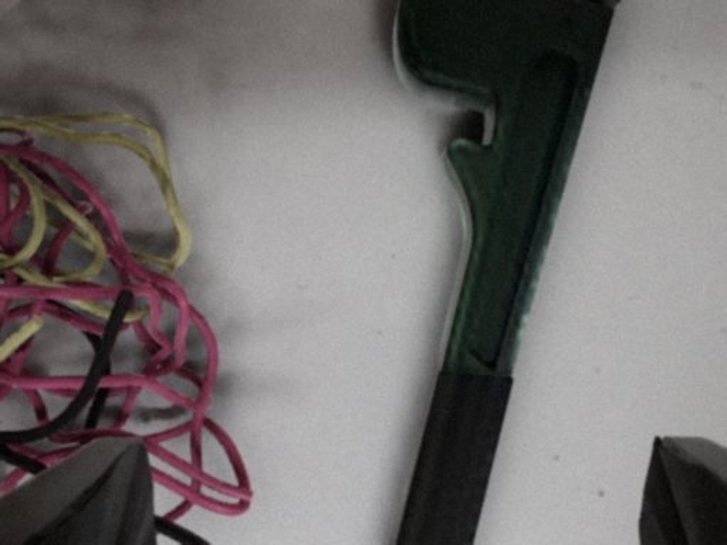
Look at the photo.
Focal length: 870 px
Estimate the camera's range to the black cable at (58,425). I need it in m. around 0.215m
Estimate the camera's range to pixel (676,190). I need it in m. around 0.273m
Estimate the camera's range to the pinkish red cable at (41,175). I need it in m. around 0.241m
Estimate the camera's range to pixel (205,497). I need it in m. around 0.222m
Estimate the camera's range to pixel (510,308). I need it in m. around 0.250m
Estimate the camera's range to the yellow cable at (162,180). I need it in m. around 0.211m
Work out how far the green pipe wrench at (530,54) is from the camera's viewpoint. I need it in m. around 0.251m
